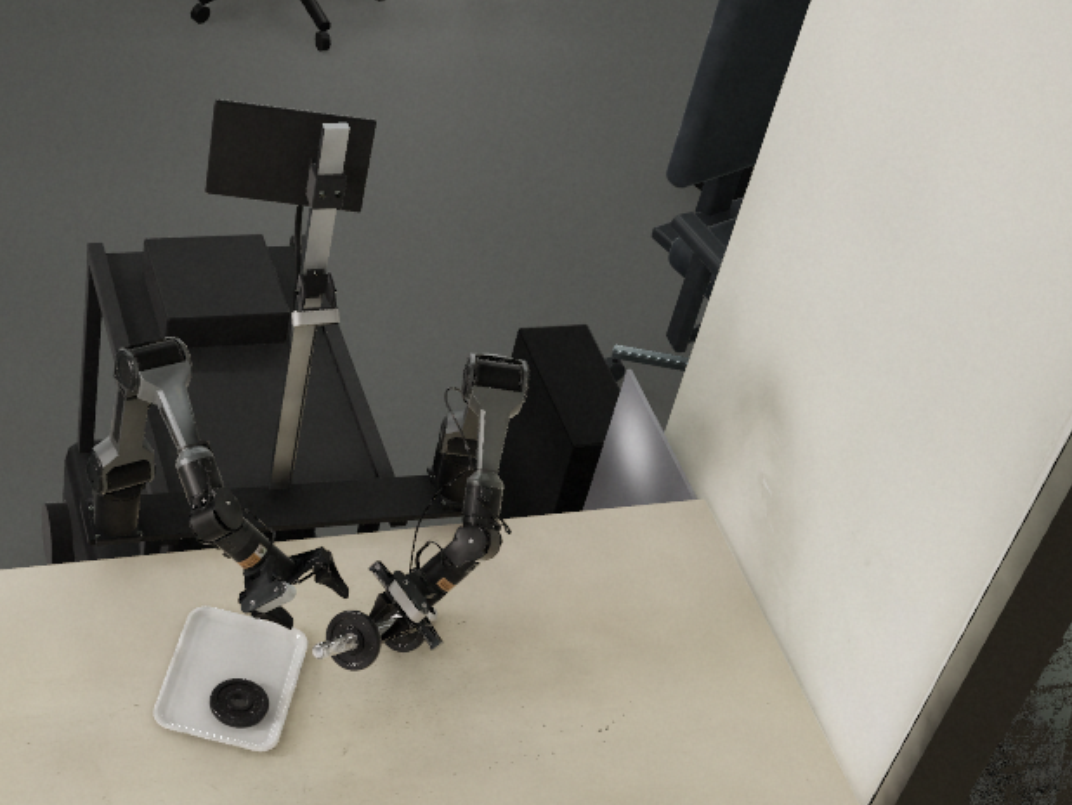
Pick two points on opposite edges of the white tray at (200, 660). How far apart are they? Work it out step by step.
Actual size ≈ 20.0 cm
Edge pixels: (171, 660), (293, 697)
Size in pixels = √((293 − 171)² + (697 − 660)²) = 127 px
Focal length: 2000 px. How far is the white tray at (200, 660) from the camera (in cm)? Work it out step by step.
Depth = focal length × actual size ÷ size in pixels = 2000 × 20.0 ÷ 127 = 315.0 cm
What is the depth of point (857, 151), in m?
2.993
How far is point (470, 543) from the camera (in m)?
3.039
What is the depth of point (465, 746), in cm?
312.3
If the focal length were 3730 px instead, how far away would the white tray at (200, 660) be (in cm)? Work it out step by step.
Depth = focal length × actual size ÷ size in pixels = 3730 × 20.0 ÷ 127 = 587.4 cm
